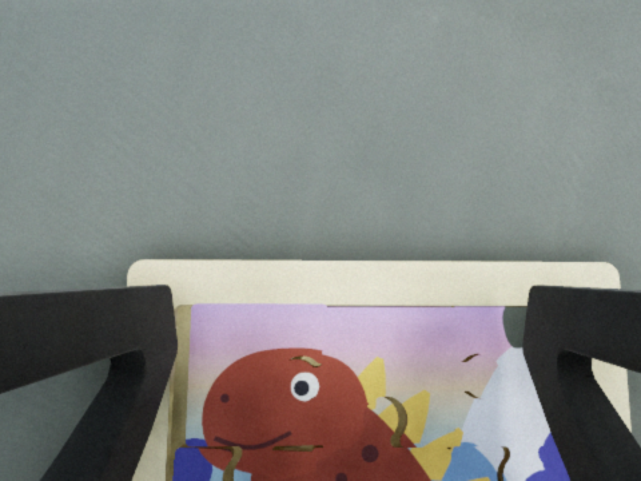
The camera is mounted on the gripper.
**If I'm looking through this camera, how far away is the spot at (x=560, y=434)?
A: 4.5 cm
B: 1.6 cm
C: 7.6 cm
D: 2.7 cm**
C

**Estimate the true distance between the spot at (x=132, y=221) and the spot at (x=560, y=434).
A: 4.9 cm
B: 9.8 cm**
B

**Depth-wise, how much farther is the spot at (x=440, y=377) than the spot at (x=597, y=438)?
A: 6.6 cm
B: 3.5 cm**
B

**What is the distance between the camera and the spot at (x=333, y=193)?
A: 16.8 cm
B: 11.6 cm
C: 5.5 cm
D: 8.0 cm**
B

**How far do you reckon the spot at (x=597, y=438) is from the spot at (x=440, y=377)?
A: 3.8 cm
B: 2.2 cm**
A

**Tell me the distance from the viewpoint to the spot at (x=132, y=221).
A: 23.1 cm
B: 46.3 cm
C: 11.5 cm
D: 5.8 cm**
C

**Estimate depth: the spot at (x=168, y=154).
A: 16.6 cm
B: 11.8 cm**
B

